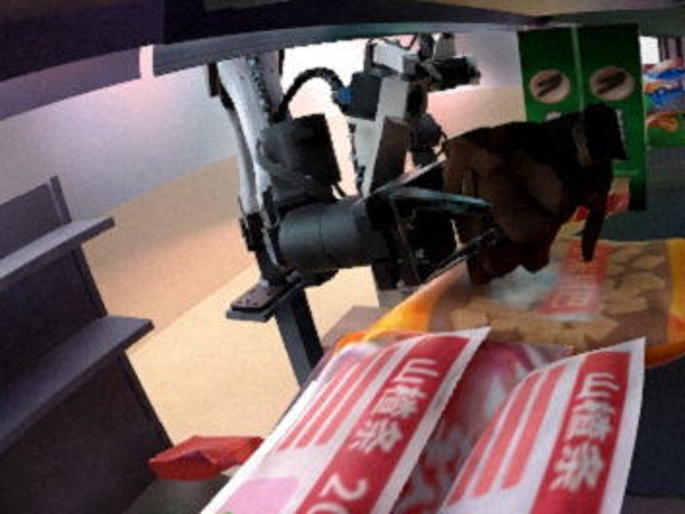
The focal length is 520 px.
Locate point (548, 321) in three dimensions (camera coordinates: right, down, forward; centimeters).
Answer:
(12.4, 3.9, 29.1)

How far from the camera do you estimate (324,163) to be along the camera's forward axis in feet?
1.31

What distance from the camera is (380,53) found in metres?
1.29

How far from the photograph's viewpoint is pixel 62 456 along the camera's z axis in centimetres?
146.6

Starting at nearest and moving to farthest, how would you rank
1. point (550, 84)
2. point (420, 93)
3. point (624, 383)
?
point (624, 383), point (420, 93), point (550, 84)

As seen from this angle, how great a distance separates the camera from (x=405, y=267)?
0.34 meters

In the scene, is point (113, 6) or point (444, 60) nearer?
point (113, 6)

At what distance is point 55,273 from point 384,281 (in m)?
1.51

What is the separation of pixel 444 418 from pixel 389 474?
0.05m

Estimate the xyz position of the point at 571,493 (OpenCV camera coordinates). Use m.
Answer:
(0.075, 0.080, 0.148)

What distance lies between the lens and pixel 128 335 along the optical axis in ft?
4.68

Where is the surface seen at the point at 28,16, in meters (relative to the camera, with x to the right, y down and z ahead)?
(-0.128, -0.094, 0.164)

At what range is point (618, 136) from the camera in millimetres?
302

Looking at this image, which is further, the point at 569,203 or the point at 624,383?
the point at 569,203

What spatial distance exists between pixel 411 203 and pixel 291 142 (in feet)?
0.38

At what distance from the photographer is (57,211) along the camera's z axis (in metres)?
1.50

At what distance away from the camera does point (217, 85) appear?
57.4 centimetres

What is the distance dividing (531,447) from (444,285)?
19.5 cm

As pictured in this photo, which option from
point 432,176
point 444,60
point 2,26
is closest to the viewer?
point 2,26

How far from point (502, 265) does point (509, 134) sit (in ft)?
0.28

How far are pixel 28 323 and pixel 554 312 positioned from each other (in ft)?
5.23

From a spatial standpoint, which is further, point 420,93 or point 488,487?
point 420,93

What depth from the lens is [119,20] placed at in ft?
0.68
